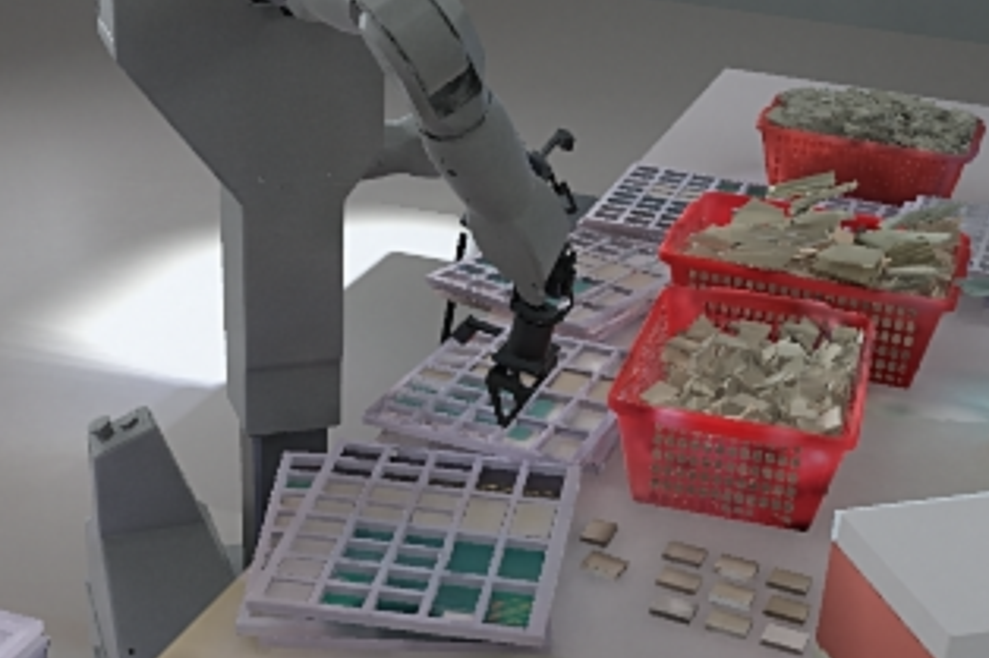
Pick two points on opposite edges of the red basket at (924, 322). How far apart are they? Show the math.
Actual size ≈ 47.0 cm
Edges: (664, 263), (944, 313)
Size in pixels = sqrt((944 - 664)^2 + (313 - 263)^2) = 284 px
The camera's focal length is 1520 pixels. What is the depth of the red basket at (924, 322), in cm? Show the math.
Depth = focal length * actual size / size in pixels = 1520 * 47.0 / 284 = 251.5 cm
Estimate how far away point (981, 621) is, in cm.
133.5
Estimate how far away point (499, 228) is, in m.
1.861
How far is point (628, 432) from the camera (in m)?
2.089
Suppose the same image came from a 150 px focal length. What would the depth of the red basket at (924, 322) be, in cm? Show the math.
Depth = focal length * actual size / size in pixels = 150 * 47.0 / 284 = 24.8 cm
